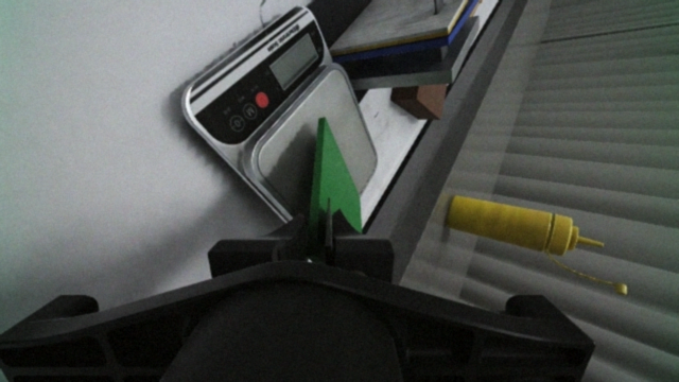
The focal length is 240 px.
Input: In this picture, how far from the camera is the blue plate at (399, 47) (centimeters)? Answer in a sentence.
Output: The distance from the camera to the blue plate at (399, 47) is 21.3 centimeters.
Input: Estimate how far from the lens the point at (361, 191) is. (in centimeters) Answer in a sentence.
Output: The point at (361, 191) sits 30.2 centimeters from the camera.
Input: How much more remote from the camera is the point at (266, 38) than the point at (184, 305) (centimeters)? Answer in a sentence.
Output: The point at (266, 38) is more remote from the camera than the point at (184, 305) by 12.4 centimeters.
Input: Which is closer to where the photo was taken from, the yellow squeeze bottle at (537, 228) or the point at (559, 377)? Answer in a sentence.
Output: Between the yellow squeeze bottle at (537, 228) and the point at (559, 377), the one more in the foreground is the point at (559, 377).
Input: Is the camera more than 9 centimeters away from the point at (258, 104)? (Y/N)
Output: Y
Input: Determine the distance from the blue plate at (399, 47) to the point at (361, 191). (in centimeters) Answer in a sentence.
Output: Taking depth into account, the blue plate at (399, 47) and the point at (361, 191) are 15.7 centimeters apart.
